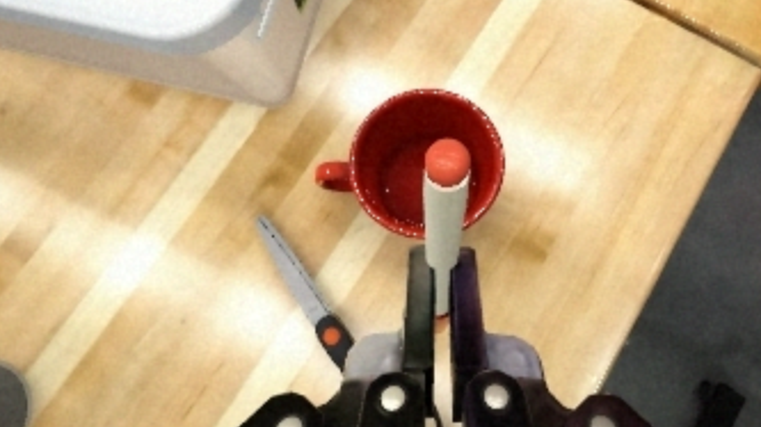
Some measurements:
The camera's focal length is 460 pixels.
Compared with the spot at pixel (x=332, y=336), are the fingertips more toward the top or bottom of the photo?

top

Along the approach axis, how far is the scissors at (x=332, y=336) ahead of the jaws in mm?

97

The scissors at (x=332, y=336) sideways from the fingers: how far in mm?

left 68

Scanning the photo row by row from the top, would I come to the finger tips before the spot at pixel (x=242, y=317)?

yes

